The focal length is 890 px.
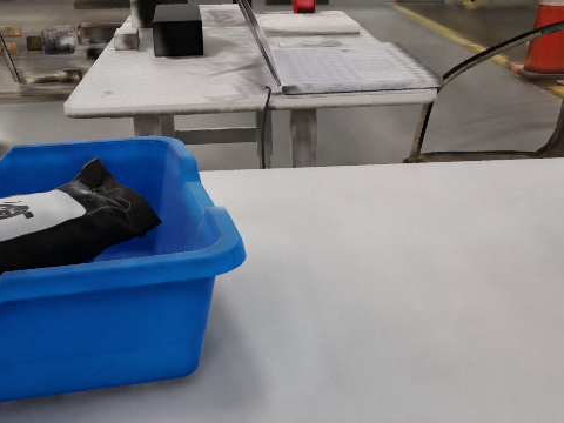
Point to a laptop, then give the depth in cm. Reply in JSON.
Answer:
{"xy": [328, 76], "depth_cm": 144.9}

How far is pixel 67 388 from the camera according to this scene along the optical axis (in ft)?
1.457

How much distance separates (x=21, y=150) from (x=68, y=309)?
0.217 meters

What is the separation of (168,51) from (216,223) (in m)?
1.363

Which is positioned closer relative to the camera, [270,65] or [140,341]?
[140,341]

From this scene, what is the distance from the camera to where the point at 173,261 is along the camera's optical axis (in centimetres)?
41.3

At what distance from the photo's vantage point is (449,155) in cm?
208.1

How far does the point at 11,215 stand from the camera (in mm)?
508

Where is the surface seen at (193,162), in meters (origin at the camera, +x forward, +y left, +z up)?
(0.570, 0.057, 0.031)

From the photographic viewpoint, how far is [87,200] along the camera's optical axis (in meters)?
0.537

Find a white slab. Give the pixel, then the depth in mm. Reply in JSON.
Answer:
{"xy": [317, 24], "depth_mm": 2020}

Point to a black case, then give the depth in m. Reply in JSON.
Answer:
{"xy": [181, 35], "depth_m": 1.762}

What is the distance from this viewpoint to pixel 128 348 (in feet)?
1.447

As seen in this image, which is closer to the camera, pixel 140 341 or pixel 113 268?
pixel 113 268

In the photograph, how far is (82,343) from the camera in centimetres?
43.2

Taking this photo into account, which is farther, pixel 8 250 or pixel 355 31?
pixel 355 31

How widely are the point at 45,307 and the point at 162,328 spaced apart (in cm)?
5.9

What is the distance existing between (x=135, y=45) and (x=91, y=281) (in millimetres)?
1523

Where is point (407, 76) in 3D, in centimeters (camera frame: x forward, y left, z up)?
(143.4, -20.2, 21.7)

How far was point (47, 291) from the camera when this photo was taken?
399 mm
